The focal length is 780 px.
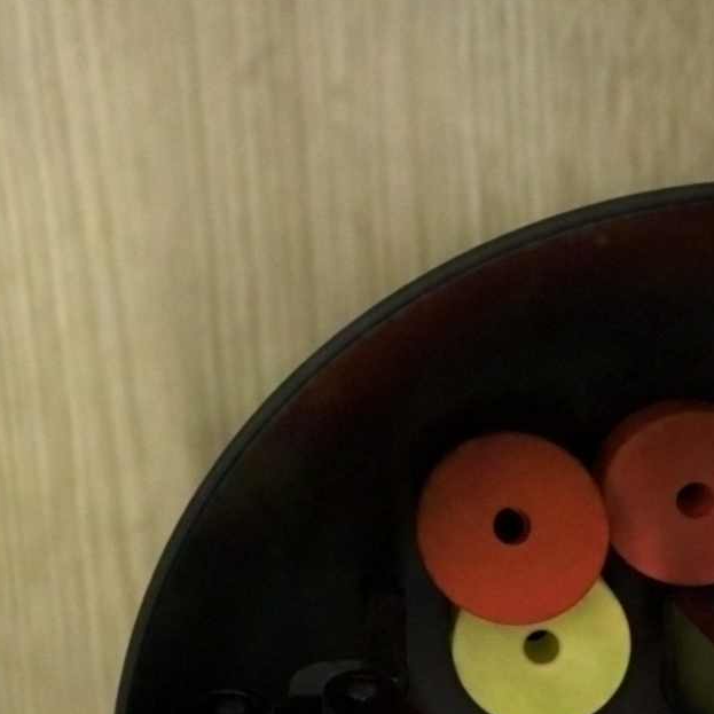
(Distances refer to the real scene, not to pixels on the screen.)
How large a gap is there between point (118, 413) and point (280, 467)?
0.189 feet

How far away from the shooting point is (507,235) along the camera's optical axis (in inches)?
3.77

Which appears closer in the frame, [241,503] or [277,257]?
[241,503]

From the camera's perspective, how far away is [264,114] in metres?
0.160

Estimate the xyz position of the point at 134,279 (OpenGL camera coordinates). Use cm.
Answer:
(-4.7, 1.6, -16.6)

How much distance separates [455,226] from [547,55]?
0.038 meters

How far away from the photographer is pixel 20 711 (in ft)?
0.586

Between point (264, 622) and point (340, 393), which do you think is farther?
point (264, 622)

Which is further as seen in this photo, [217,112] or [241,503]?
[217,112]

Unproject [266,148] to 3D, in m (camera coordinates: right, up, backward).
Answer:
(-0.019, 0.043, -0.161)

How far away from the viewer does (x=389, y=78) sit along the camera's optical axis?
15.9 cm

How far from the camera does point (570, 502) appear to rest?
0.147m

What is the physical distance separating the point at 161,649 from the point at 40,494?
2.95 inches

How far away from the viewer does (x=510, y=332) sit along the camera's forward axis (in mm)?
145

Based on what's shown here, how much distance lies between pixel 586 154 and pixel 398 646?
10.2 centimetres

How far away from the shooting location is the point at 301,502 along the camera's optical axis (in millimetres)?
145

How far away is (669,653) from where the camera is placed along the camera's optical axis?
0.502 feet
